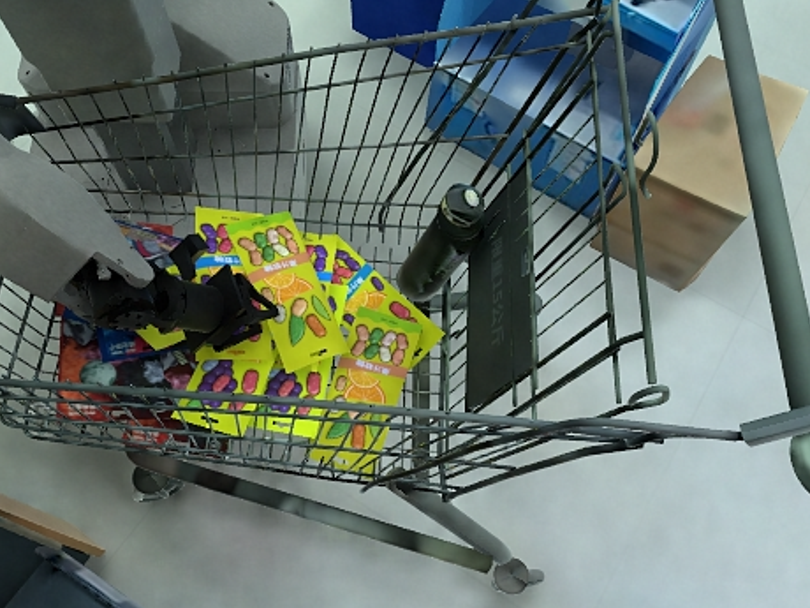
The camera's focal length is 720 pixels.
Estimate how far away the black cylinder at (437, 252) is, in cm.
100.5
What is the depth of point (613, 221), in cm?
151.6
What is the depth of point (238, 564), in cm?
132.0
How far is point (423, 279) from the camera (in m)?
1.015
